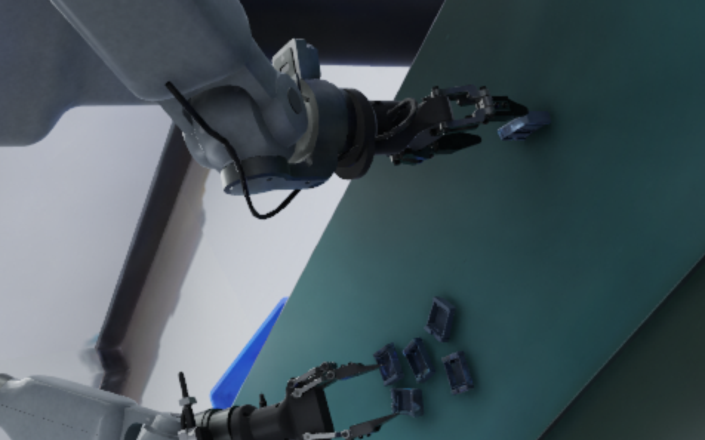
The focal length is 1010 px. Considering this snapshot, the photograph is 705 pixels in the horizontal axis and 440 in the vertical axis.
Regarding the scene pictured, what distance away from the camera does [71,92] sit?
44.90 inches

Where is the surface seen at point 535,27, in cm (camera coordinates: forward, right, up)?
(105.0, 18.2, 19.1)

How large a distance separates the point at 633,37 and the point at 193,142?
0.413 metres

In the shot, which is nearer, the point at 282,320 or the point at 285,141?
the point at 285,141

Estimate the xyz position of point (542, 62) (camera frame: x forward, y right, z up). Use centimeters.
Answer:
(104.4, 18.9, 15.5)

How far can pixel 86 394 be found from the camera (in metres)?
1.257

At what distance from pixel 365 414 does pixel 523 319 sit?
328 millimetres

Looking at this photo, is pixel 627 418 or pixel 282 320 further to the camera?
pixel 282 320

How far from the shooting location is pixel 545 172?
1.047 m

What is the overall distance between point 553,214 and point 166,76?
1.469 feet

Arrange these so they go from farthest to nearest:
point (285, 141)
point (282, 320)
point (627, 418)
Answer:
1. point (282, 320)
2. point (627, 418)
3. point (285, 141)

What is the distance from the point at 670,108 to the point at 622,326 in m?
0.206

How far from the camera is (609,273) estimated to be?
986mm

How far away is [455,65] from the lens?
114.9 cm

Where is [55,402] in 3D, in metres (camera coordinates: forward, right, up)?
(1.258, -0.378, -0.231)

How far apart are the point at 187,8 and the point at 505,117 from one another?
0.360 meters

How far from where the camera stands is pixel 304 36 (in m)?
1.281

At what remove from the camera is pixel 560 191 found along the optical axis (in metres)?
1.032

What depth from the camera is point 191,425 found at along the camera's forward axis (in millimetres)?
1167

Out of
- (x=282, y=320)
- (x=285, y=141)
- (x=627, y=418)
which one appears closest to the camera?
(x=285, y=141)

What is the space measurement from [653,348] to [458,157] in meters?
0.315

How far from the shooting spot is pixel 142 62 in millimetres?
761
